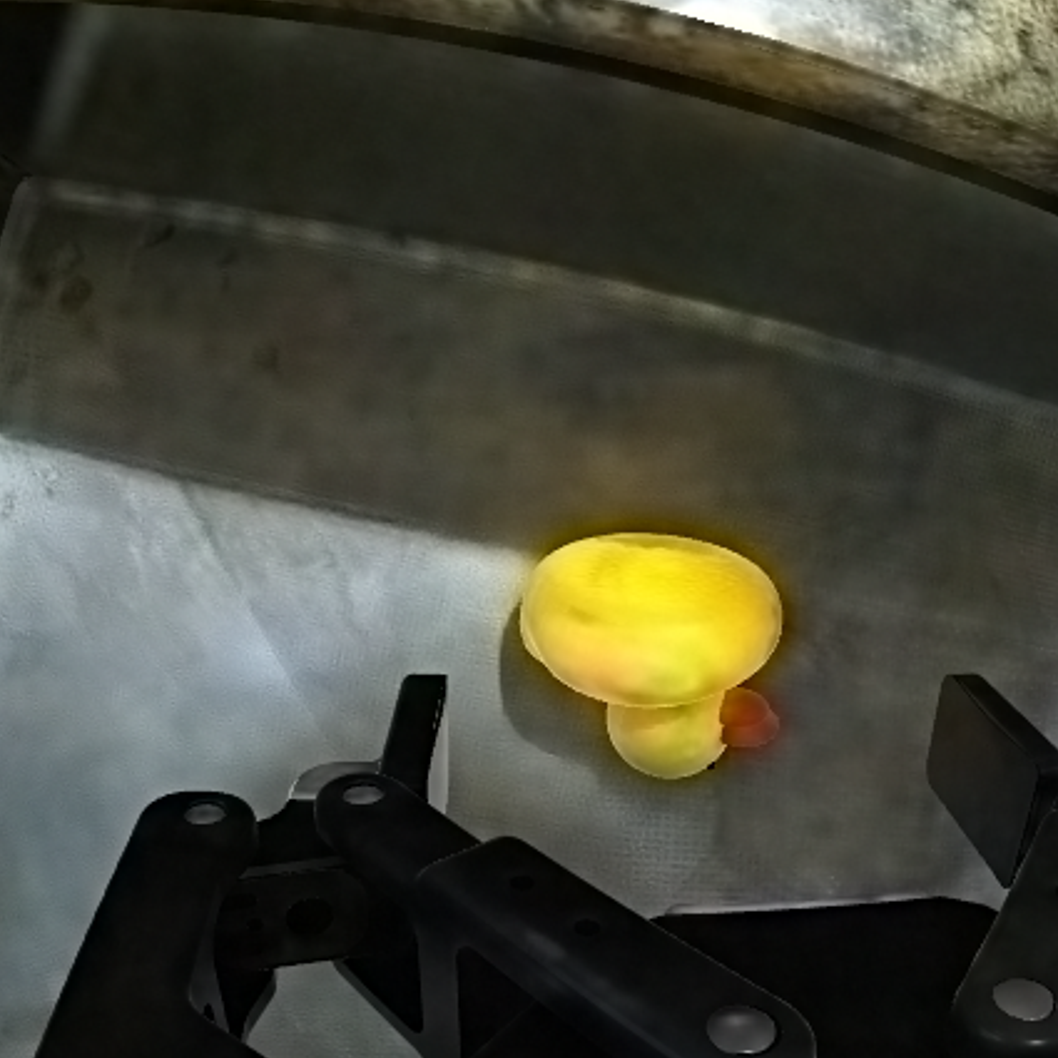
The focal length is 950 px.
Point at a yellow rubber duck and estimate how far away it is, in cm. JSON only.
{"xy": [660, 593], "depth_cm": 24.2}
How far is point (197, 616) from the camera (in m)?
0.284
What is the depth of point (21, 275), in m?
0.277
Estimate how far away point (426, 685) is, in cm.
14.6
